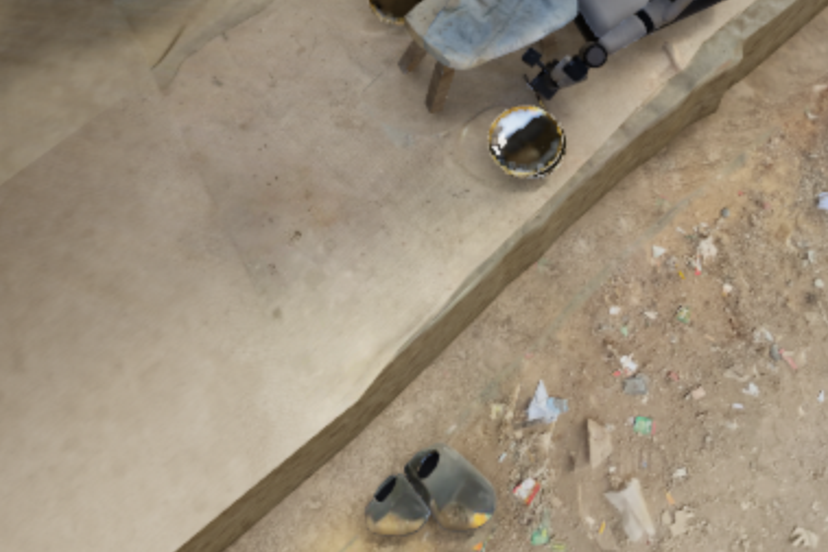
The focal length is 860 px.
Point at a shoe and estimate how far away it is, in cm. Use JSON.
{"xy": [403, 509], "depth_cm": 249.9}
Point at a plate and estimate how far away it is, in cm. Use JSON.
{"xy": [538, 129], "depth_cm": 242.4}
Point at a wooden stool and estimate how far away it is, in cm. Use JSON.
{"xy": [411, 18], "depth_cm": 229.5}
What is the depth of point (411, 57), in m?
2.51
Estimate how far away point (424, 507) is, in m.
2.52
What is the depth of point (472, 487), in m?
2.50
